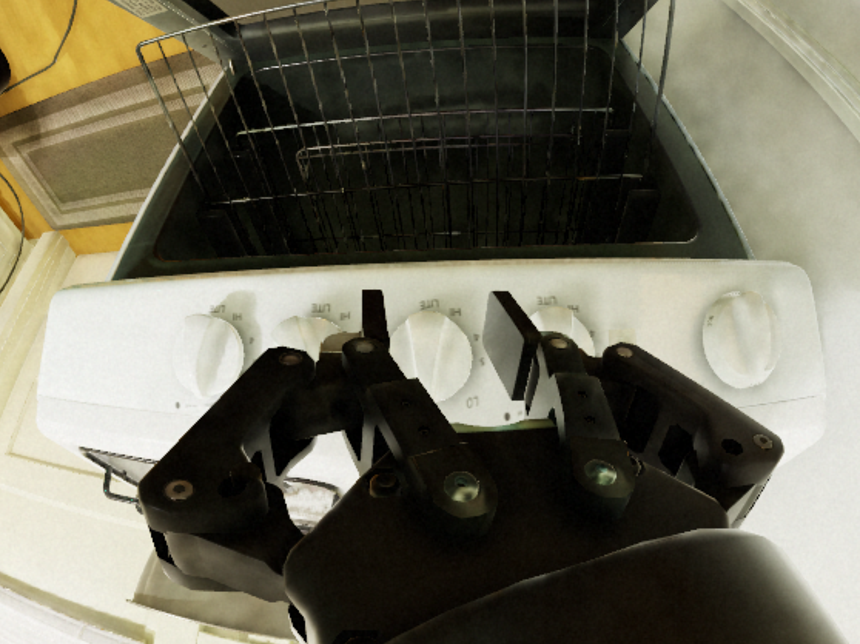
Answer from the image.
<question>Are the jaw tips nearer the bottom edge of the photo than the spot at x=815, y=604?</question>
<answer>No.</answer>
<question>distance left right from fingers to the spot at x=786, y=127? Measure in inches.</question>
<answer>The left/right gap between the gripper fingers and the spot at x=786, y=127 measures 14.3 inches to the right.</answer>
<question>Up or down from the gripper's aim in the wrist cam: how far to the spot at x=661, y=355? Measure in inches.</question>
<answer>In the end effector frame, the vertical misalignment between the approach axis and the spot at x=661, y=355 is 2.5 inches down.</answer>
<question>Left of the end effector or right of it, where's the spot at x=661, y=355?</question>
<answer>The spot at x=661, y=355 lies to the gripper's right.</answer>
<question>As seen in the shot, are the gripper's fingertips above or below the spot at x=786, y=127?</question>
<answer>The gripper's fingertips appear below the spot at x=786, y=127 in the shot.</answer>
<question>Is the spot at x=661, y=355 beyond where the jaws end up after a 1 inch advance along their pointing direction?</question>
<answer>Yes</answer>
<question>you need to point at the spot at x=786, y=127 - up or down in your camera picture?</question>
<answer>Going by the hand-eye camera, the hand must shift toward the spot at x=786, y=127 up.</answer>
